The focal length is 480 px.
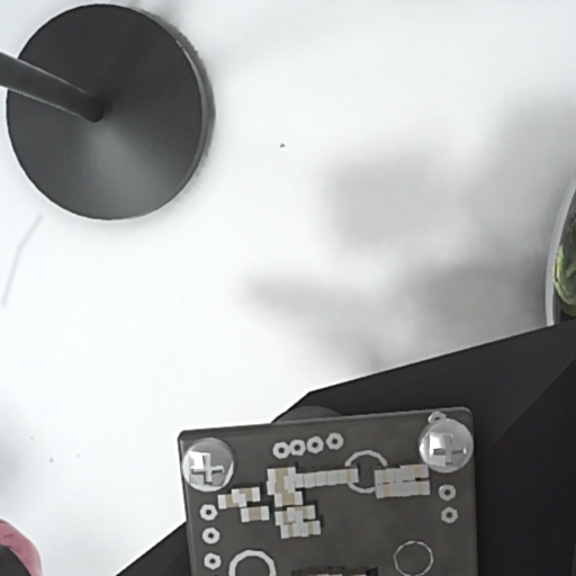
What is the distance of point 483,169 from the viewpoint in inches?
7.34

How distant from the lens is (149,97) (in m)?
0.185

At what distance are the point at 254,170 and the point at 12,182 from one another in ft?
0.356

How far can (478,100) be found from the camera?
0.601 feet

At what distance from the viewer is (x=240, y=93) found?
0.194 metres

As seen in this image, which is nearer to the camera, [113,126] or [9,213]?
[113,126]

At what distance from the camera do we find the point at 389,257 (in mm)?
196

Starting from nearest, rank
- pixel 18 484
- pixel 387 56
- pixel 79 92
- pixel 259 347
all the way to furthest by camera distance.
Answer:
1. pixel 79 92
2. pixel 387 56
3. pixel 259 347
4. pixel 18 484

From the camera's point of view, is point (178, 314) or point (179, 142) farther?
point (178, 314)

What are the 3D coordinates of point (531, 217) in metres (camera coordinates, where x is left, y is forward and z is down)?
(-0.095, 0.187, -0.027)

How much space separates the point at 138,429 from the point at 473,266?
163mm

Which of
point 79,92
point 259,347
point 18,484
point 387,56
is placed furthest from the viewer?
point 18,484

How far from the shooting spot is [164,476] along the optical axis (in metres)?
0.223

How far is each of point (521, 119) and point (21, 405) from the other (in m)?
0.250

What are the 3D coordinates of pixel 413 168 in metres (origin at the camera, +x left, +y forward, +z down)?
(-0.050, 0.190, -0.047)

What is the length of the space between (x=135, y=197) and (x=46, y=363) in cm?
9.2

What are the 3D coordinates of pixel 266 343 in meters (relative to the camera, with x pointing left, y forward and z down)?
(0.009, 0.207, 0.024)

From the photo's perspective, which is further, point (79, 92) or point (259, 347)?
point (259, 347)

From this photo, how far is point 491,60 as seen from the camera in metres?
0.181

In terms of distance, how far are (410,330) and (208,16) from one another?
151mm

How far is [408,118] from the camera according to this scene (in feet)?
0.614

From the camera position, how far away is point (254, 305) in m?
0.206

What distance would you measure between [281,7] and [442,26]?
0.204ft
